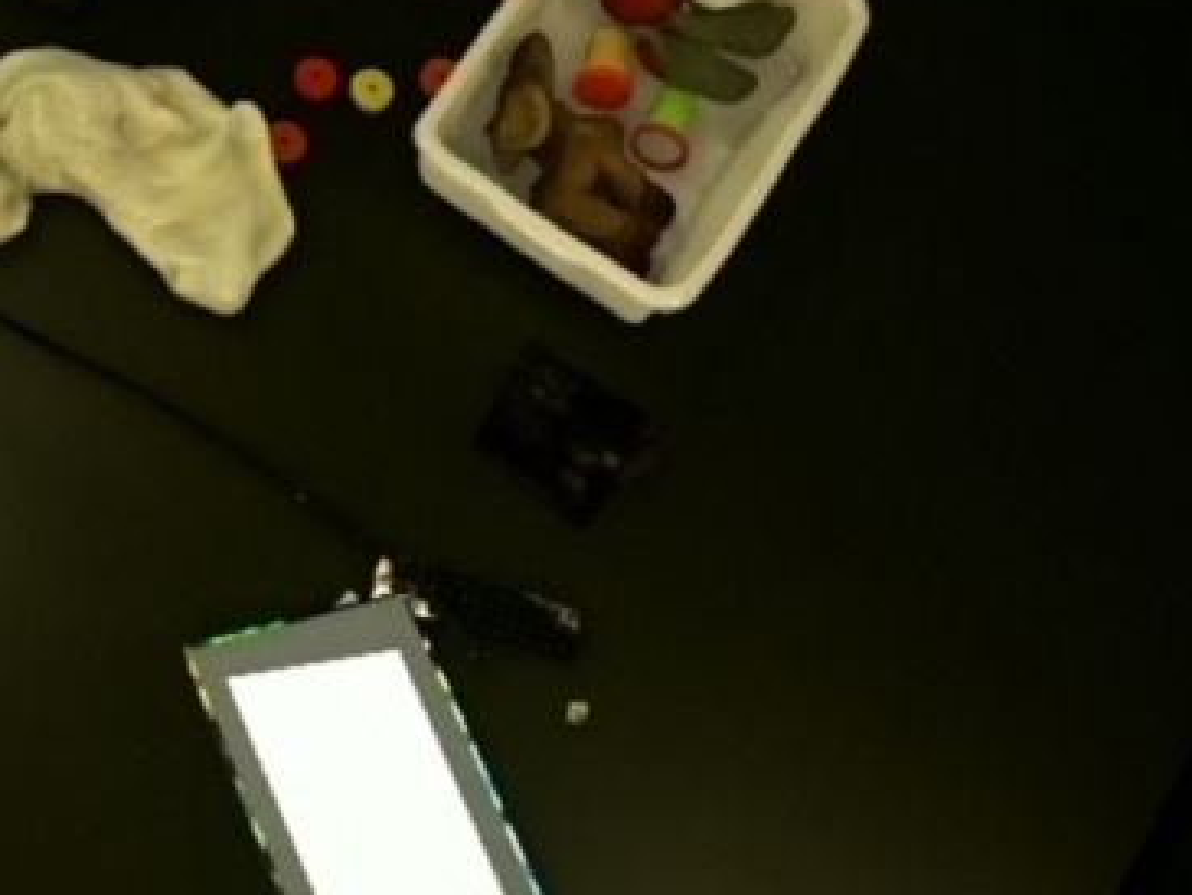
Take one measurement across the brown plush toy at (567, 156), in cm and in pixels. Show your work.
Physical size ~ 18.7 cm
Opposite edges: (503, 83), (651, 251)
Apparent size = sqrt((651 - 503)**2 + (251 - 83)**2) = 224 px
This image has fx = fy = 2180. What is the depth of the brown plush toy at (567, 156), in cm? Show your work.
Distance from the camera = focal length * physical size / apparent size = 2180 * 18.7 / 224 = 182.0 cm
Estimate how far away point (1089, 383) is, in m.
1.891
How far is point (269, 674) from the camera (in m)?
1.615
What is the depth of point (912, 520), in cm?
182.5
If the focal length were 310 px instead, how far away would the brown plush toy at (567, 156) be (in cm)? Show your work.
Distance from the camera = focal length * physical size / apparent size = 310 * 18.7 / 224 = 25.9 cm
